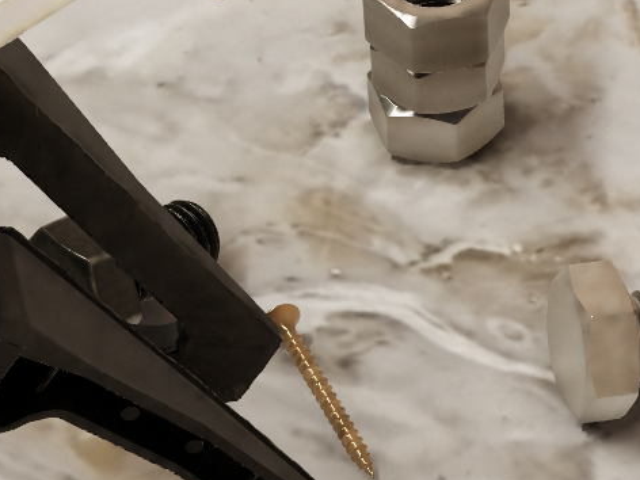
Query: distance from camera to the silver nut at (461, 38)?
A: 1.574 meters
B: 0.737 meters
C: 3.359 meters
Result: B
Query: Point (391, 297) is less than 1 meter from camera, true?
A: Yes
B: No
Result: A
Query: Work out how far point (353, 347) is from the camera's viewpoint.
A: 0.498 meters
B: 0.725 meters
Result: B
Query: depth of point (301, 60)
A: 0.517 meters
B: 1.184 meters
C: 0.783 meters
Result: C
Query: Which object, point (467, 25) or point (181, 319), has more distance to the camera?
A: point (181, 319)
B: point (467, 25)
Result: B
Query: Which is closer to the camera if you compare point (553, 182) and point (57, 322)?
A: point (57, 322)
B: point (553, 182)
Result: A
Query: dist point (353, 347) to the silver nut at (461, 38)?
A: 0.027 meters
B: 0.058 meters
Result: B
